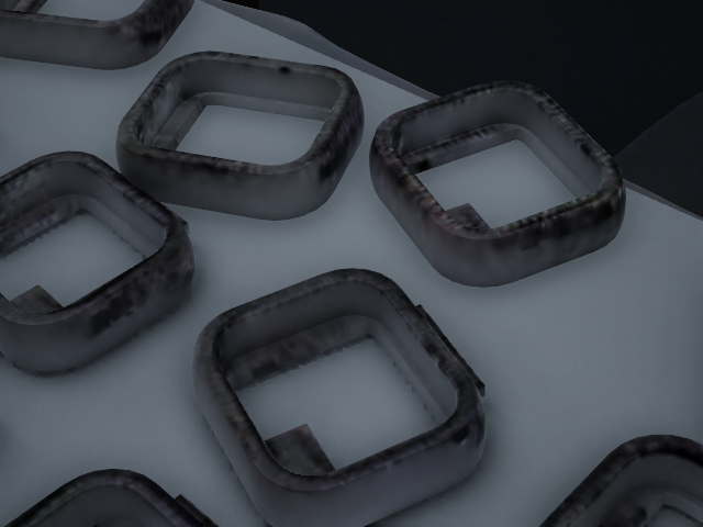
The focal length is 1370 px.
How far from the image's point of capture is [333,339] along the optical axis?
0.259 meters

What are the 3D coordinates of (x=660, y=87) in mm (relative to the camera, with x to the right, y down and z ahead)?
(369, -210, 1634)

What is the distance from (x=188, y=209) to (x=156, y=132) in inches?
0.96

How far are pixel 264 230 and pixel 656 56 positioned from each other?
1469 mm

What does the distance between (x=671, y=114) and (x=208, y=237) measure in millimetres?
956

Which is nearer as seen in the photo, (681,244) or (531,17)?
(681,244)

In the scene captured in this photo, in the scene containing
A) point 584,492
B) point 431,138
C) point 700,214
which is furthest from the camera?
point 700,214

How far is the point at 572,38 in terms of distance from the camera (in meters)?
1.724

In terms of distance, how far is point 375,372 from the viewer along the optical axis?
0.255 m

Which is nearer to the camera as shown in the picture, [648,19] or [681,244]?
[681,244]

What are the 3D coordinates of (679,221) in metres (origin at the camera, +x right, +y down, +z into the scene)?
(0.067, -0.009, 0.281)

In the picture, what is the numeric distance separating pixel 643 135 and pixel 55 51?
2.938 ft

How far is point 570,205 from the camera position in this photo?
0.267 m

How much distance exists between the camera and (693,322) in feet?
0.850

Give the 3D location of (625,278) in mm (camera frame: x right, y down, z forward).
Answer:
(54, 3, 269)

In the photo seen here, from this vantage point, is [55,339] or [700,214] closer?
[55,339]

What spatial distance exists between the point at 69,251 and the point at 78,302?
33mm

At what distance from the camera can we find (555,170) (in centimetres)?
29.3

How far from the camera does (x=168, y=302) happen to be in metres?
0.268

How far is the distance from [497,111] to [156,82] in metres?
0.077

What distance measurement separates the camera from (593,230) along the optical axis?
26.9cm

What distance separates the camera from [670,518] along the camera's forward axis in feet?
0.742

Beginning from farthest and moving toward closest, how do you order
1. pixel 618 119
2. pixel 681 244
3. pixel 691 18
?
pixel 691 18, pixel 618 119, pixel 681 244
